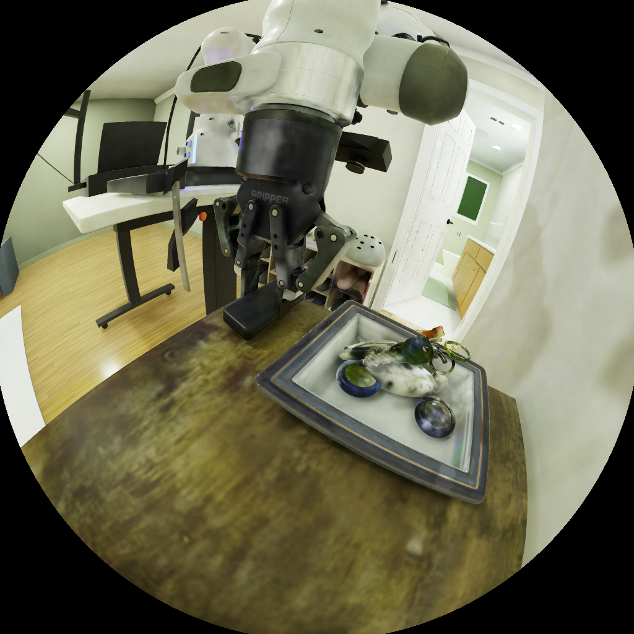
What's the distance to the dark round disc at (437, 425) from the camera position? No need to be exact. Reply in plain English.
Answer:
Estimated at 13 centimeters.
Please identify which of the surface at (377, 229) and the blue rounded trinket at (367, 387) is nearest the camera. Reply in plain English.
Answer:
That would be the blue rounded trinket at (367, 387).
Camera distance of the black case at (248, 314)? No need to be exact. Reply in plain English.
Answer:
The black case at (248, 314) sits about 19 centimeters away.
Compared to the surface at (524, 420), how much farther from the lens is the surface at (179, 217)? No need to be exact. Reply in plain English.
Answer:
16 centimeters behind.
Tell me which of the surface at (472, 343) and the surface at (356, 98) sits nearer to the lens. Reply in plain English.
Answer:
The surface at (356, 98), it seems.
